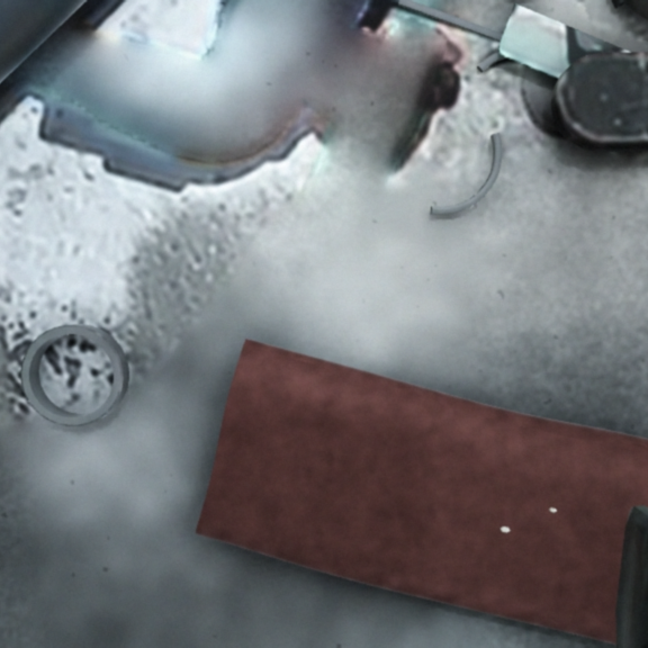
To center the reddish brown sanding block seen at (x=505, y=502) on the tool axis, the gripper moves 43mm to the right and 38mm down.
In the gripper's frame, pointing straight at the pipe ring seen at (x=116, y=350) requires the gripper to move down.
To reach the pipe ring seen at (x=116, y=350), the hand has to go left.
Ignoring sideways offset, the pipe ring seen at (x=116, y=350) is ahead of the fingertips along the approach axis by 115mm.
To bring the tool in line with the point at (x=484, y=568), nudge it right.
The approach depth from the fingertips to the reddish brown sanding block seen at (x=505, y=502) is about 92mm.
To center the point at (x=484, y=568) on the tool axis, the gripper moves 39mm to the right and 51mm down.
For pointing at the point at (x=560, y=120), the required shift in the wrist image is up.
